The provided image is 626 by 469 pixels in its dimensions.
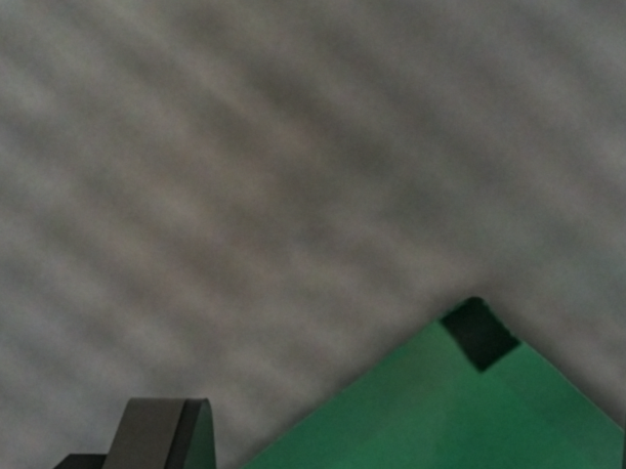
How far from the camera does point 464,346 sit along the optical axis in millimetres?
159

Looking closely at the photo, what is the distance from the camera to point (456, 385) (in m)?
0.161

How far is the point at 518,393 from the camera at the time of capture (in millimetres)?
161

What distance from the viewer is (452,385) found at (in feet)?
0.527

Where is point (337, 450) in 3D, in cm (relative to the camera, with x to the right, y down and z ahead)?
(0.3, 2.8, 16.7)

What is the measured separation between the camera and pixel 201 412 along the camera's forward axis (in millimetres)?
116

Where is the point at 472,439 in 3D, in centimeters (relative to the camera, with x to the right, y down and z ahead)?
(2.0, 2.6, 16.3)

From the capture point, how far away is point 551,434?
164mm

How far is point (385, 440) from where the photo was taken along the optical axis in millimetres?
165

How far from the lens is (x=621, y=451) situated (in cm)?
16.5

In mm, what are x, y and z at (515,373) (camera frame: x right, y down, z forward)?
(25, 17, 160)

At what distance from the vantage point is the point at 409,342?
0.159m
